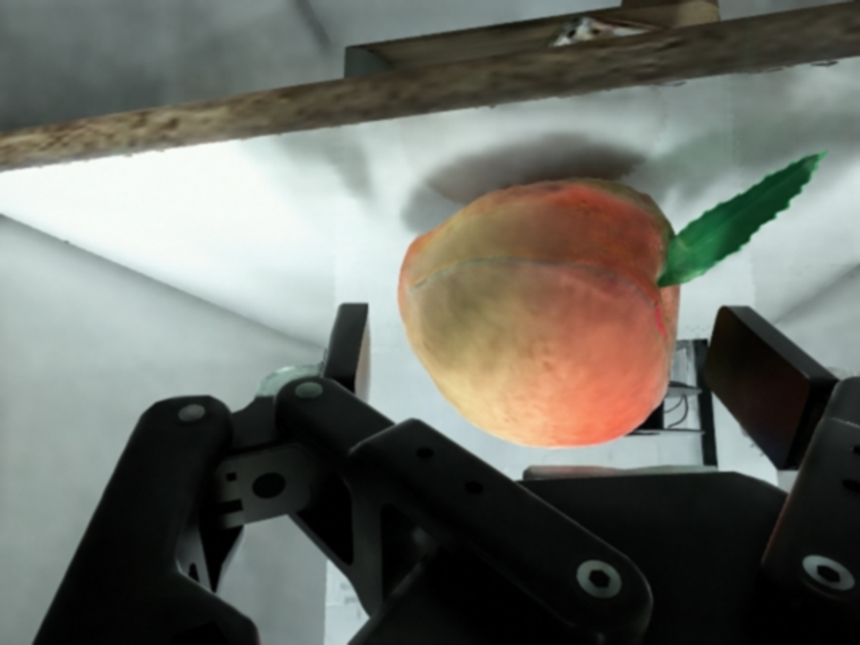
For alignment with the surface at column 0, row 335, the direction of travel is left.
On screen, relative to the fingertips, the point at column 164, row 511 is lower.
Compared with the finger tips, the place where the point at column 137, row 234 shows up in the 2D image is higher.
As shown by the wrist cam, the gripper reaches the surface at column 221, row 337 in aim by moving down.
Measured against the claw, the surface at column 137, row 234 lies left.
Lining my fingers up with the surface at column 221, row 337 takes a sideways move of 13 centimeters left.
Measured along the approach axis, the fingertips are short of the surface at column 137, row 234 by 6 centimeters.
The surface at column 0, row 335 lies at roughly 19 centimeters from the camera.
